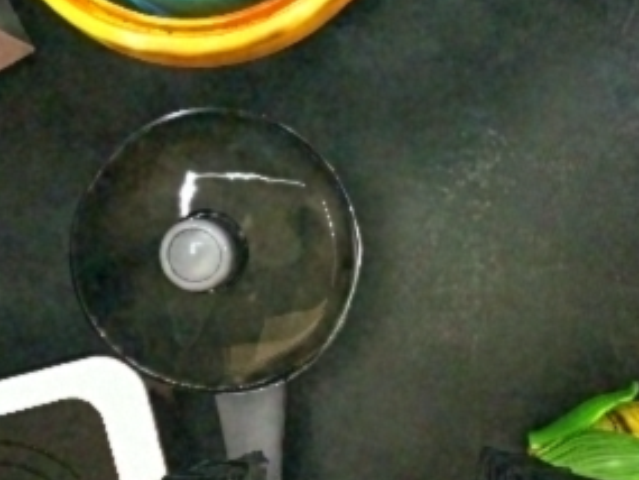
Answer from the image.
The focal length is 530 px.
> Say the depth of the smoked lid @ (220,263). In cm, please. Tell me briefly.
20.1 centimeters.
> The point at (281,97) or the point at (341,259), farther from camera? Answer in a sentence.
That's the point at (281,97).
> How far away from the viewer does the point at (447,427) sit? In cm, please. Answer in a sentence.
The camera is 25.4 centimeters from the point at (447,427).
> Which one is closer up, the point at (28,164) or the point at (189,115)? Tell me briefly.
Looks like the point at (189,115).
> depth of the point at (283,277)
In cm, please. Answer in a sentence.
The depth is 21.4 centimeters.
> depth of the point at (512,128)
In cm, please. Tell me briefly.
Approximately 24.8 centimeters.
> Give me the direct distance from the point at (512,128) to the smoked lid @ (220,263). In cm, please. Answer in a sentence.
That's roughly 15.1 centimeters.
